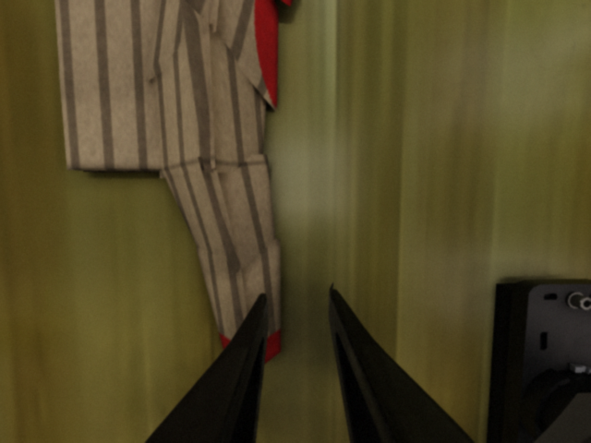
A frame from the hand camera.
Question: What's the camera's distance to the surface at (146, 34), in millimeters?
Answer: Depth: 132 millimeters.

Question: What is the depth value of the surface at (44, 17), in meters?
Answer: Roughly 0.148 meters from the viewpoint.

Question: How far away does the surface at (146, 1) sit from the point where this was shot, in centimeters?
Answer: 13.1 centimeters, roughly.

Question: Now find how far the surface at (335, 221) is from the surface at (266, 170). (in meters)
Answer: About 0.074 meters, straight-line.

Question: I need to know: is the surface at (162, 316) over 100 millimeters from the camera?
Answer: Yes.

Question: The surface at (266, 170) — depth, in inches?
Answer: The depth is 5.6 inches.

